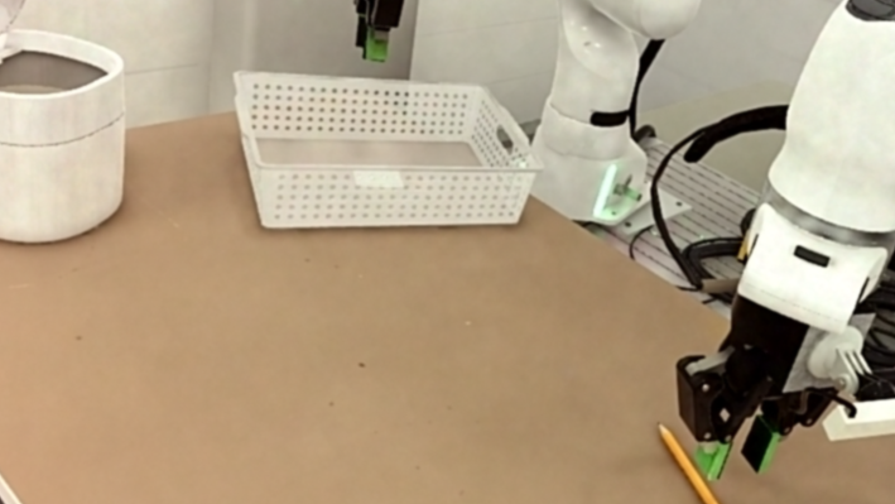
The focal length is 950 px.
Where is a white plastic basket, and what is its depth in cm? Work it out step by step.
Pixel: (388, 174)
Opposite edges: (243, 150), (533, 150)
Span in pixels = 533 − 243 = 290 px
Physical span ≈ 29.9 cm
Depth = focal length × physical span / span in pixels = 950 × 29.9 / 290 = 97.9 cm
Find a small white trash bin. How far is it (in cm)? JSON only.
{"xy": [5, 174], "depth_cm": 77.8}
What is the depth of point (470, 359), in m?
0.810
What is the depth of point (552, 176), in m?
1.320
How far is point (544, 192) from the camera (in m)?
1.330
